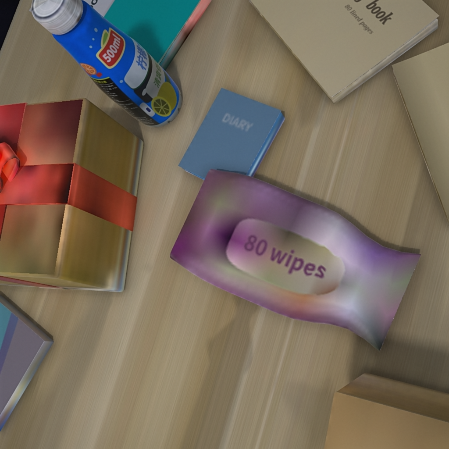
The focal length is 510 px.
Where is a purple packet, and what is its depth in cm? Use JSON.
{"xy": [319, 276], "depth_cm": 46.1}
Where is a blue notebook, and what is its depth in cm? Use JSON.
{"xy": [240, 132], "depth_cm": 56.9}
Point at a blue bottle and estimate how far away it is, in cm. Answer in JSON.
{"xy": [119, 79], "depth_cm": 53.1}
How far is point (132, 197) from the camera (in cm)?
61.1
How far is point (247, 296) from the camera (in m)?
0.489
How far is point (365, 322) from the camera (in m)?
0.451
